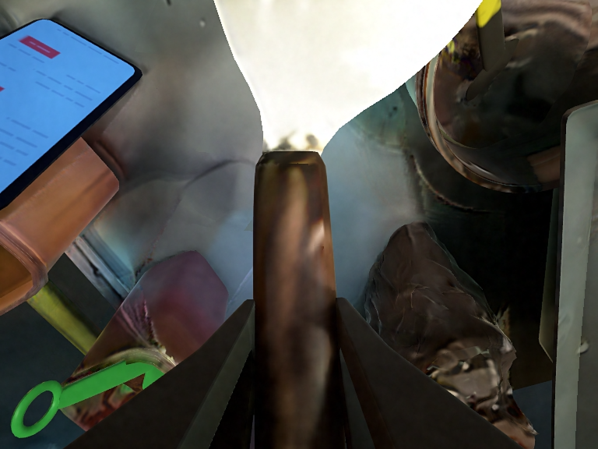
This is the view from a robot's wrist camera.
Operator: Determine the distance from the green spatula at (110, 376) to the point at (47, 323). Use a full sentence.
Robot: The distance of the green spatula at (110, 376) from the point at (47, 323) is about 161.2cm.
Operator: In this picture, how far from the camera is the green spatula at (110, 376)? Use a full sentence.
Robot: The green spatula at (110, 376) appears at a camera distance of 24.2cm.
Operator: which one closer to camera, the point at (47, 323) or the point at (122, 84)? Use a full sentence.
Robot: Of the point at (122, 84) and the point at (47, 323), the one nearer the lens is the point at (122, 84).
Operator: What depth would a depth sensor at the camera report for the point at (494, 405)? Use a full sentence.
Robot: Looking through the camera, the point at (494, 405) is about 30.1cm away.
